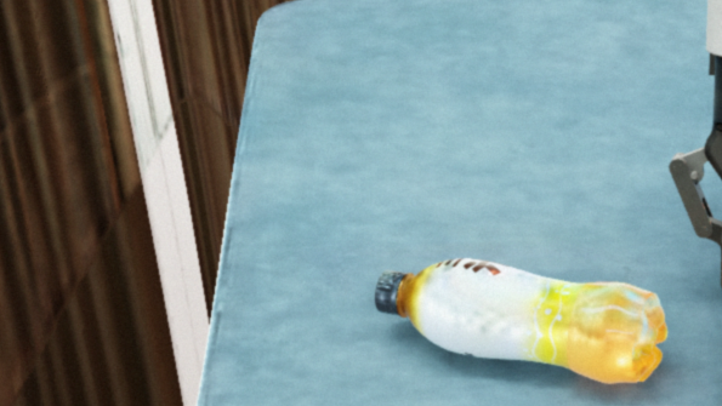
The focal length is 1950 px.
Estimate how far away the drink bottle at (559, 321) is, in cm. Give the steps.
Real size ≈ 18.9 cm
Endpoints: (398, 289), (661, 342)
Apparent size = √((661 - 398)² + (342 - 289)²) = 268 px
Distance from the camera = focal length · real size / apparent size = 1950 · 18.9 / 268 = 137.5 cm
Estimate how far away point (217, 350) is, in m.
1.39
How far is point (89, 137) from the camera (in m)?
2.01
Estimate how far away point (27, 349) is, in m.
2.09
